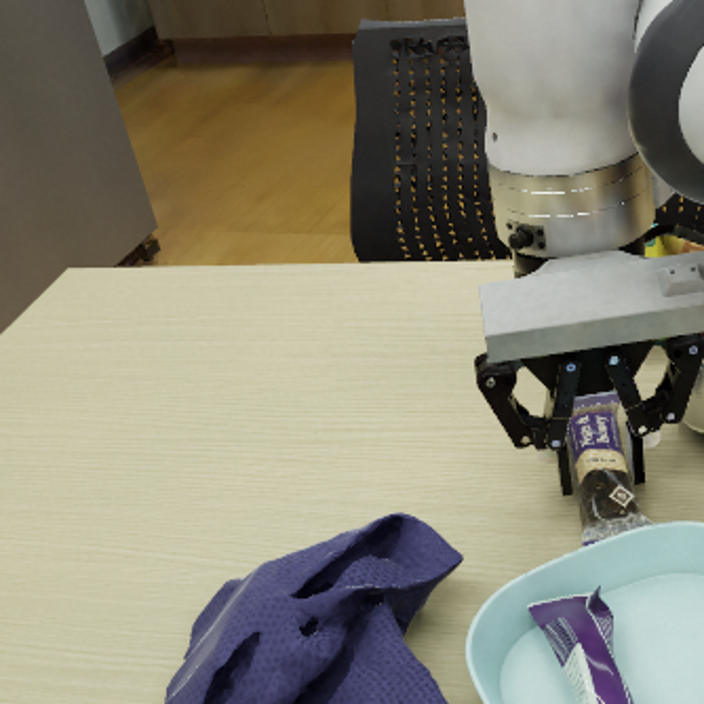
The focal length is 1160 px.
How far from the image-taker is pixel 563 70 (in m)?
0.559

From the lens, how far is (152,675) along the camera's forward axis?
0.670 m

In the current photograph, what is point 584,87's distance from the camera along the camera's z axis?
56.4 centimetres

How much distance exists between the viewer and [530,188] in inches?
23.52

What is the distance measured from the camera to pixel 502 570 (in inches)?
26.91

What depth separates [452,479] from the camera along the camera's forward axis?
30.34 inches

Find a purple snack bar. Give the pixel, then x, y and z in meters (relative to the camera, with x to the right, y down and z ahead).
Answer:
(587, 660), at (0.117, 0.153, 0.557)

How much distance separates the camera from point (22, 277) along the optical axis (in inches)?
97.12

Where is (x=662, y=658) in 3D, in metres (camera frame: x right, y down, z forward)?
(0.165, 0.162, 0.590)

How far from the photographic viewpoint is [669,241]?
33.54 inches

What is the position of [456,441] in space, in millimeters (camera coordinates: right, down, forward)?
(73, 63, 807)

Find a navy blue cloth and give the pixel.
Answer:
(296,677)
